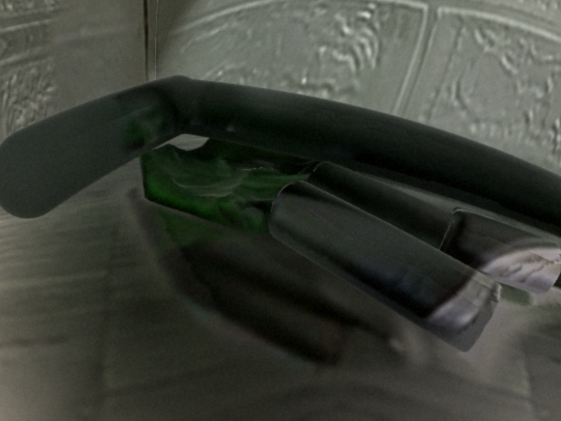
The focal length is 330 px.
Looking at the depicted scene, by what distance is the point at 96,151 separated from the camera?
5.22 inches

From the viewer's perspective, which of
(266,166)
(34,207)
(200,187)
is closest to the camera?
(34,207)

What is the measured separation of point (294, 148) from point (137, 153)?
8.5cm

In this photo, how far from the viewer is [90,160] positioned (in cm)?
13.0

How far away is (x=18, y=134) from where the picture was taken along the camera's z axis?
0.341 ft

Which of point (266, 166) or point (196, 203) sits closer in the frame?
point (196, 203)

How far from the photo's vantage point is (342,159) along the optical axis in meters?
0.171

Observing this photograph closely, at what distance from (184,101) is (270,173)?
68mm

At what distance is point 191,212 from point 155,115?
0.186ft

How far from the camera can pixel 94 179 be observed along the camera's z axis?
0.141 meters

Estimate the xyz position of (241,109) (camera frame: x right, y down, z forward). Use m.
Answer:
(-0.022, -0.055, 0.175)

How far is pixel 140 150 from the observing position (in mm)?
164

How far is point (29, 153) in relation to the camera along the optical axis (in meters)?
0.103

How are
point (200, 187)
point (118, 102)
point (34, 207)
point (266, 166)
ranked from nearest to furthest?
point (34, 207), point (118, 102), point (200, 187), point (266, 166)

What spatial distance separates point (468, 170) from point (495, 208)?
1.14 inches

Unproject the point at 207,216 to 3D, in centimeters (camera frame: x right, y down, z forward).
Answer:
(-3.6, 0.3, 16.0)

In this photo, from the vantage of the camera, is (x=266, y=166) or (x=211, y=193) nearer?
(x=211, y=193)

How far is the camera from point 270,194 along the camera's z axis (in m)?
0.166

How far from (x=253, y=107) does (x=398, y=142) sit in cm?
7.9

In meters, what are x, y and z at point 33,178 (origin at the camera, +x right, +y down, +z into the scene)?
(-0.098, -0.015, 0.105)

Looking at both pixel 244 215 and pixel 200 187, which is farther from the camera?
pixel 200 187

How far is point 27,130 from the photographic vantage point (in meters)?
0.107

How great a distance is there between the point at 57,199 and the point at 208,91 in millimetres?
103
